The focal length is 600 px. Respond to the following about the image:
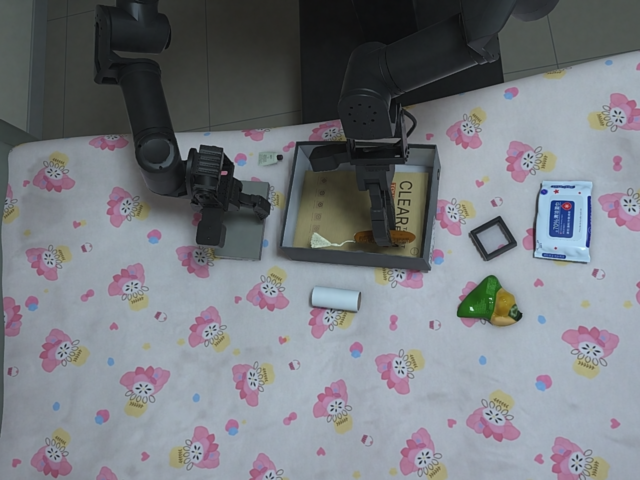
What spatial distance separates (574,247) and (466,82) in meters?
0.66

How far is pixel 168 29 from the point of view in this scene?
1.12 m

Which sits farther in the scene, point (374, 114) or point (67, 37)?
point (67, 37)

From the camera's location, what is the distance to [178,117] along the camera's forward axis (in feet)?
7.27

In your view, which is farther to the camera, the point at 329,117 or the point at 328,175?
the point at 329,117

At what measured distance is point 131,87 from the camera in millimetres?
1096

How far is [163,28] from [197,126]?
108.5cm

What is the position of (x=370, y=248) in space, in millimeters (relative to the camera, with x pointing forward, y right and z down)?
(1265, 106, 17)

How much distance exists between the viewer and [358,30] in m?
1.79

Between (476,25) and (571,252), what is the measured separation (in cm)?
59.6

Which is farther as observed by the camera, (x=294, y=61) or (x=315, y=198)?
(x=294, y=61)

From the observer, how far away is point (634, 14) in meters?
1.93

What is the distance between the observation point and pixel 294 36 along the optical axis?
2.19m

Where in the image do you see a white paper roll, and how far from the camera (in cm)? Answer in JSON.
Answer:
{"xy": [319, 292], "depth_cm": 127.0}

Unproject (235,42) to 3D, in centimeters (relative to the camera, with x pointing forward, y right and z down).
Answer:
(223.7, -31.3, -73.4)

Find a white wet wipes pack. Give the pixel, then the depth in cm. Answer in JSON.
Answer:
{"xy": [565, 201], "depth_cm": 120.5}

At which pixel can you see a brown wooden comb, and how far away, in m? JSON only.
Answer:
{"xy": [316, 240], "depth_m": 1.218}

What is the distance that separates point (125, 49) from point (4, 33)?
1.43 metres

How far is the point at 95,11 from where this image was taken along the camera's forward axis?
108.2cm

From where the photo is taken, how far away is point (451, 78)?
1.67 metres
